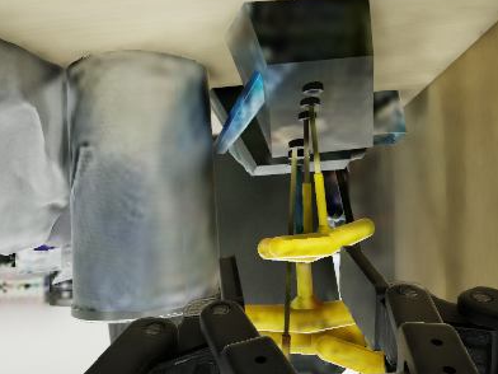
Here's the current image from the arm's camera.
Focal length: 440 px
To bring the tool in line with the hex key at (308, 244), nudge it right.
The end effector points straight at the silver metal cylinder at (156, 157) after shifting 5.9 cm left and 2.8 cm up.
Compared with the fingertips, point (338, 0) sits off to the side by 3.2 cm right.
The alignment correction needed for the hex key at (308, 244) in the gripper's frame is 2.3 cm right and 1.4 cm down.
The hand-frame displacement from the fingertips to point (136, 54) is 6.9 cm left, 8.6 cm up and 11.3 cm forward.
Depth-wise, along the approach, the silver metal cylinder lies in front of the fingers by 9.6 cm.
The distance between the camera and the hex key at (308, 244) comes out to 23.2 cm.
